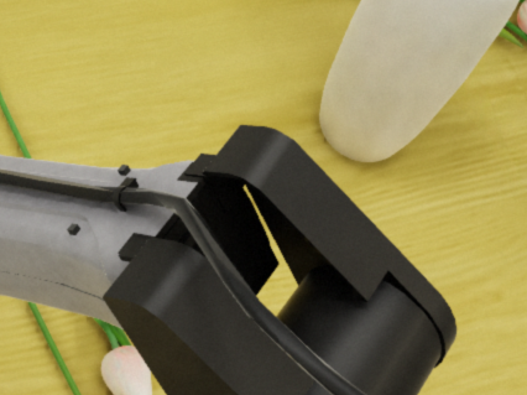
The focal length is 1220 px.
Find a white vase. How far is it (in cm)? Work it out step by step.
Location: (405, 41)
Edge pixels: (352, 16), (467, 77)
Span in the image = sqrt((467 - 352)**2 + (77 - 16)**2) = 130 px
Actual span ~ 9.4 cm
Distance from the camera = focal length * actual span / span in the image = 1220 * 9.4 / 130 = 88.2 cm
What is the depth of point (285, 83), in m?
1.020
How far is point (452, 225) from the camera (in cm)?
98.6
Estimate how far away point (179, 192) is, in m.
0.452
